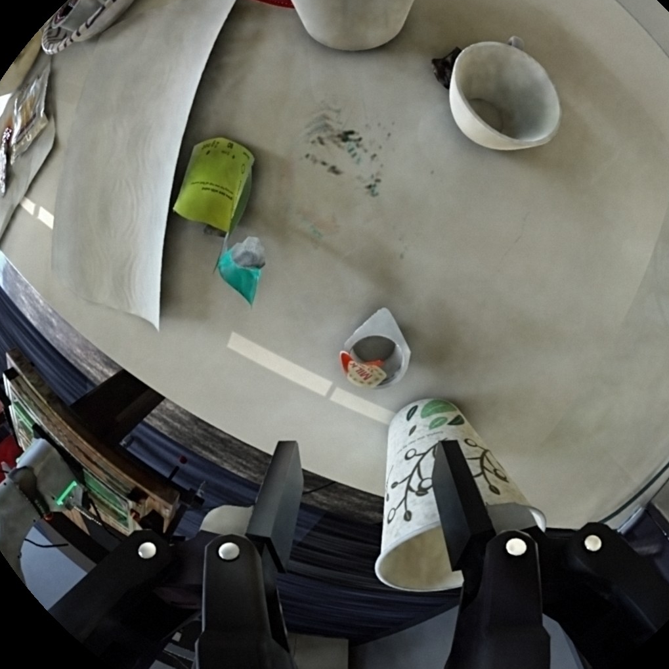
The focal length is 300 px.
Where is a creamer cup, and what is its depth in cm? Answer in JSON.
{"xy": [383, 358], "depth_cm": 19.7}
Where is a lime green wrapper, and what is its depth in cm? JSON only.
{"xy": [215, 160], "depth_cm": 15.0}
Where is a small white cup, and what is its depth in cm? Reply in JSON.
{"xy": [499, 113], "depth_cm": 14.9}
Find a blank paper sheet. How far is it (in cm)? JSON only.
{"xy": [127, 108], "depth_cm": 14.1}
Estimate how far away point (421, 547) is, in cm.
14.5
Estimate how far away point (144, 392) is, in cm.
65.8
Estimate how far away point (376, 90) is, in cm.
15.0
